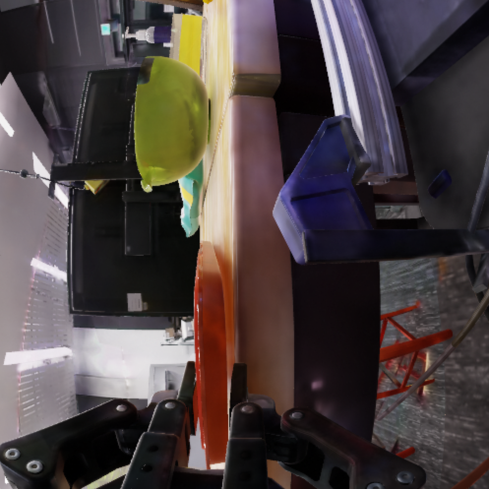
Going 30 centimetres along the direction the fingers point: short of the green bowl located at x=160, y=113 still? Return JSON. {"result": false}
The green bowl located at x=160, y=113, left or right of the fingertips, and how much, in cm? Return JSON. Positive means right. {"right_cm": -7.6}
